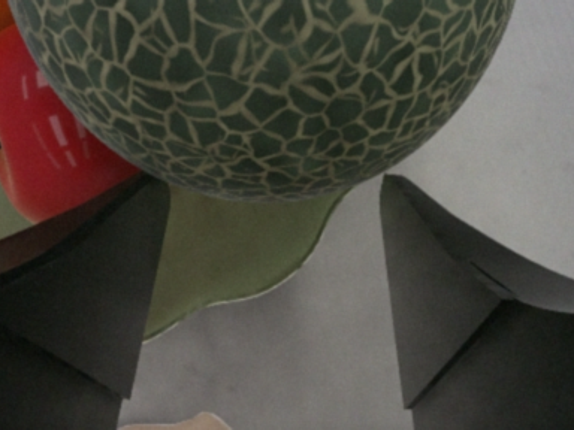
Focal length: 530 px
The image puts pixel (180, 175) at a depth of 0.124 meters.
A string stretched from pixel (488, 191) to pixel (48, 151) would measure 0.180 meters.
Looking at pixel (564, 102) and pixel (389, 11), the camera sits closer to pixel (389, 11).
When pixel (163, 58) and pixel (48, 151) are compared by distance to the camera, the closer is pixel (163, 58).
